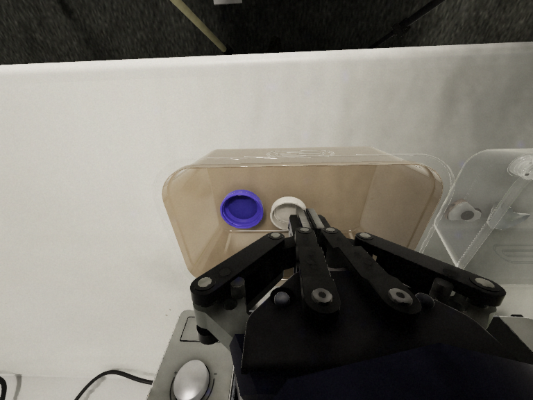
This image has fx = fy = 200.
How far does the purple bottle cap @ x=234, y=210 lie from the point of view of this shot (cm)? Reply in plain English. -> Roughly 19.0cm.
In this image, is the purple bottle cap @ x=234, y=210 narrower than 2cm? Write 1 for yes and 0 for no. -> 0
